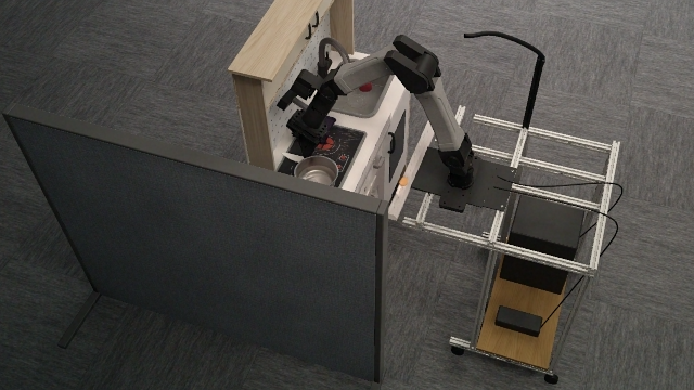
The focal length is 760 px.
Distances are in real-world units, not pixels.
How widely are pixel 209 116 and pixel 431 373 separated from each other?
1448mm

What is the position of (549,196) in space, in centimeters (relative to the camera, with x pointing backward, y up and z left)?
(-205.9, -0.4, -54.9)

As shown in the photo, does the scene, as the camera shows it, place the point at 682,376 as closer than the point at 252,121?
No

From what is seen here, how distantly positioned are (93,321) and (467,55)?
1931mm

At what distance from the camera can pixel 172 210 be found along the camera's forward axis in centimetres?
202.4

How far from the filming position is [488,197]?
2.031 metres

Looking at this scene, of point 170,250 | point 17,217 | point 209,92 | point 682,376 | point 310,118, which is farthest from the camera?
point 209,92

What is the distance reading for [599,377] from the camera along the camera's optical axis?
2.389m

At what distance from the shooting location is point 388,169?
244.6 cm

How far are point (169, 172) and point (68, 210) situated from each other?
0.519m

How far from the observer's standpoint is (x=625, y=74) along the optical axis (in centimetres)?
328.4

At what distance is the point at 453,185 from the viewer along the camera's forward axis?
2024mm

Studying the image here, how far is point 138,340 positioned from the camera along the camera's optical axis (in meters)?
2.508

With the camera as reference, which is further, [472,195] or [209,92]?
[209,92]

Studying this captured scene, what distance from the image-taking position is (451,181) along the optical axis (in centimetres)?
202.4

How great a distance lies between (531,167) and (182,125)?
1.581 meters

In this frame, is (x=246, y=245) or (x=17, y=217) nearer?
(x=246, y=245)

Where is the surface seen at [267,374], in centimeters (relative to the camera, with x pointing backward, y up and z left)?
(-242.1, -57.3, 25.5)

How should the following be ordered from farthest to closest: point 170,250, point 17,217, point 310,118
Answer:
point 17,217 → point 170,250 → point 310,118

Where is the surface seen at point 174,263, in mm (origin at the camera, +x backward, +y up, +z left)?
(-2253, -205, 514)

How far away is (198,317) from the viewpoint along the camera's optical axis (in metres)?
2.480

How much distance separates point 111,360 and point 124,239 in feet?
1.542

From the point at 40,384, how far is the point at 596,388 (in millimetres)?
1758
